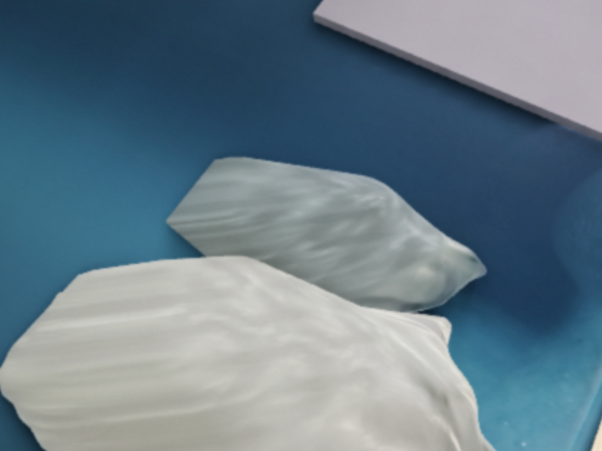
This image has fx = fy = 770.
camera proximity the point at <149, 266> vs the point at <220, 316> - the point at <220, 316>
line length the point at <220, 316> to the point at <89, 96> - 15.3 inches
the point at <474, 161> distance from the point at <90, 375> - 16.4 inches
